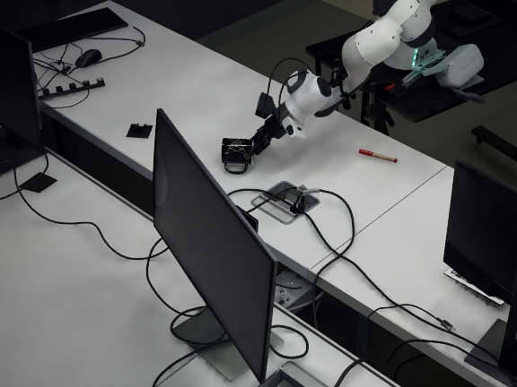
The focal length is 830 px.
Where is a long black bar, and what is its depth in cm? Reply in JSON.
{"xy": [79, 89], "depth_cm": 295.9}
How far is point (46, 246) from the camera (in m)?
2.32
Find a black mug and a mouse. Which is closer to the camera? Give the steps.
Black mug: pixel (234, 155), depth ≈ 261.4 cm
Mouse: pixel (84, 58), depth ≈ 309.5 cm
Depths: 261.4 < 309.5
Closer: black mug
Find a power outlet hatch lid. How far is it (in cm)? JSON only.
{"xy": [284, 216], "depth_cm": 247.0}
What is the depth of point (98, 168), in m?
3.83
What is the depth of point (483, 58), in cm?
302.4
